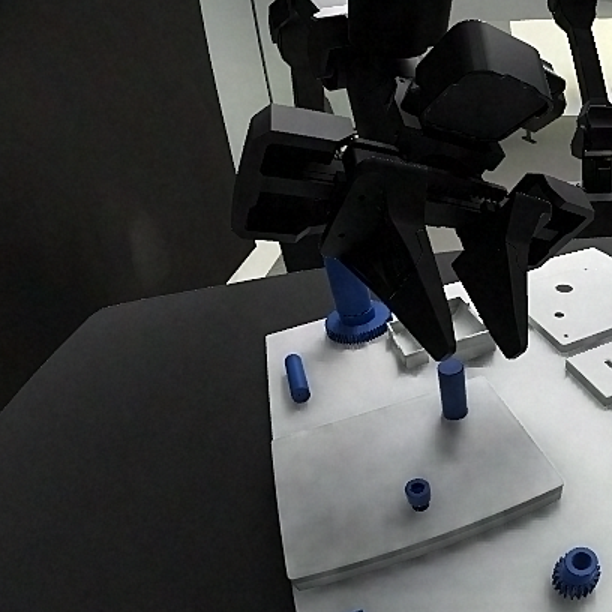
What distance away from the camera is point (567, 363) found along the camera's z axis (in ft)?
0.879

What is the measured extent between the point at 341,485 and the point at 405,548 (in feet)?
0.183

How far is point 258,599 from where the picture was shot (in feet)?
0.645

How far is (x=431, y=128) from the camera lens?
0.187m

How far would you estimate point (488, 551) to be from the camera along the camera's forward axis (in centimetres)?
17.7

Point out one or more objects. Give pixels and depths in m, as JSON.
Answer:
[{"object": "blue cylinder peg", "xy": [446, 380], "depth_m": 0.235}]

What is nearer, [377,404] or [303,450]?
[303,450]

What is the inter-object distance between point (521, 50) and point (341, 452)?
9.23 inches

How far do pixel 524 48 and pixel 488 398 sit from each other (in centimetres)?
20.4

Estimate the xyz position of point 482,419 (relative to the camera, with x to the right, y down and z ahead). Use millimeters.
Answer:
(105, 68, 240)

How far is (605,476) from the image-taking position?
18.6cm

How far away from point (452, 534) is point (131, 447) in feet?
0.896

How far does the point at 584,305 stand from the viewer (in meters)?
0.320

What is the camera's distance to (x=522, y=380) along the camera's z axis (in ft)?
0.907

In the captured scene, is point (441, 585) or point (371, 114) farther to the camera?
point (371, 114)

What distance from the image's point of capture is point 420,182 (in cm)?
16.4

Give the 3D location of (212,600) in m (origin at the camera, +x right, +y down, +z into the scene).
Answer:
(-0.061, 0.159, 0.201)

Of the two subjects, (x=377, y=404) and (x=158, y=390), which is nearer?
(x=377, y=404)
